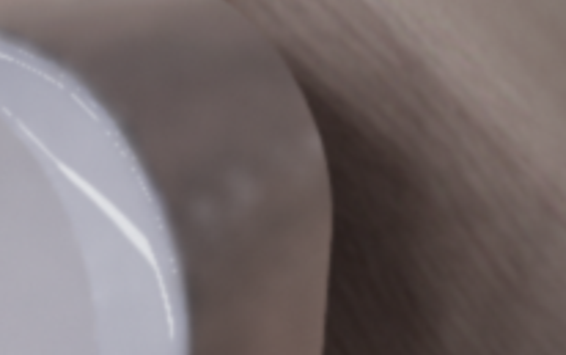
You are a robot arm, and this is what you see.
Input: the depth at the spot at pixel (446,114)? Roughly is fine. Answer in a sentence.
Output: The depth of the spot at pixel (446,114) is 4 inches.
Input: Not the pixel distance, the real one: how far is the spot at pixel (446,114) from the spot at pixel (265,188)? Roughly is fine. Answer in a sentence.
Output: From the spot at pixel (446,114) to the spot at pixel (265,188) it is 2 inches.
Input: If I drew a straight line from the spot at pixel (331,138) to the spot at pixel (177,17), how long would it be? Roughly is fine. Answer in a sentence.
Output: A string stretched from the spot at pixel (331,138) to the spot at pixel (177,17) would measure 2 inches.
